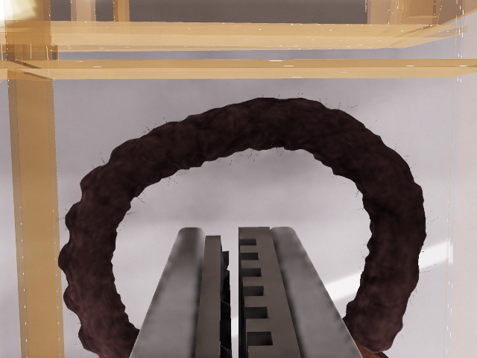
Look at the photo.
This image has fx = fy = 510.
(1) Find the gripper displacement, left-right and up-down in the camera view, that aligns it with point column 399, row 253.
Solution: 27 mm to the right and 2 mm up
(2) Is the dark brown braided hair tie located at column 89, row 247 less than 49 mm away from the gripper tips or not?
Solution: yep
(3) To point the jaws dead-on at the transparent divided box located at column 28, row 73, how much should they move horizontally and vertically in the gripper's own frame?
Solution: 31 mm to the left and 30 mm up
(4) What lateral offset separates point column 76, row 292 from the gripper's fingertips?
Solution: 26 mm to the left
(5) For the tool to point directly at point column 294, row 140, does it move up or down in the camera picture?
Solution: up
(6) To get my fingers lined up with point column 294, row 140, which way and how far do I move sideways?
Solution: 10 mm to the right
